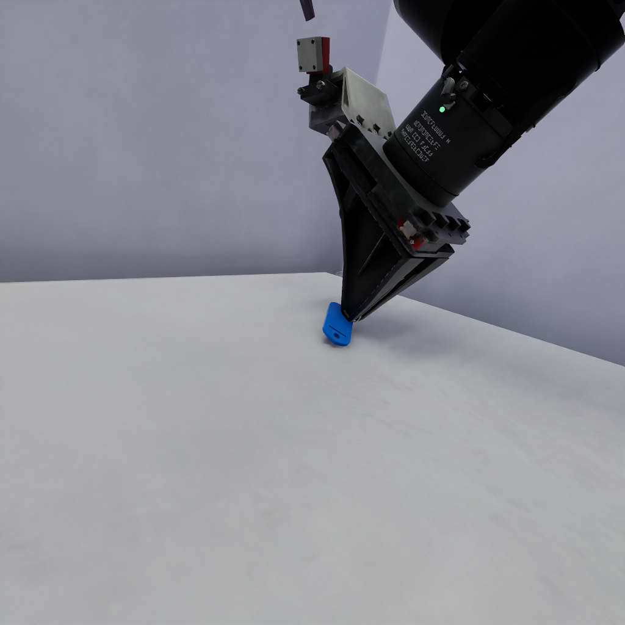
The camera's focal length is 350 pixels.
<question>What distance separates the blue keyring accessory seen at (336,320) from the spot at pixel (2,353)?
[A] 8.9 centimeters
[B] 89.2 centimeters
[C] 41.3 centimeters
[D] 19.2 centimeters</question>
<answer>D</answer>
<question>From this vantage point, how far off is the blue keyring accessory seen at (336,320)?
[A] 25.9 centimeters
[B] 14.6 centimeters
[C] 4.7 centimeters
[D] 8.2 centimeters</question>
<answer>A</answer>
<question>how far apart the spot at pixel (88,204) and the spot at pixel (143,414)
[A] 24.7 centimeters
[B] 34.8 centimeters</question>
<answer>A</answer>
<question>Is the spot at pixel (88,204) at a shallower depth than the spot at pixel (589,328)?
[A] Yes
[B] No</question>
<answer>A</answer>
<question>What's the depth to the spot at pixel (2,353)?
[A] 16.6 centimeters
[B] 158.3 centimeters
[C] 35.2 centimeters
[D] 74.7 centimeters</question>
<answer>A</answer>
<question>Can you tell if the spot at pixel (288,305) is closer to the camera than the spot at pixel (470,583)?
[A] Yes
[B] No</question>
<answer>B</answer>
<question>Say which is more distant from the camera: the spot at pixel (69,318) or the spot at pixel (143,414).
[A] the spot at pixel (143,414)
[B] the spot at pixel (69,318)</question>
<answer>B</answer>
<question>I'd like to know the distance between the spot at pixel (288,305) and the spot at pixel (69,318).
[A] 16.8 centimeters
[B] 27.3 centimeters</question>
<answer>A</answer>
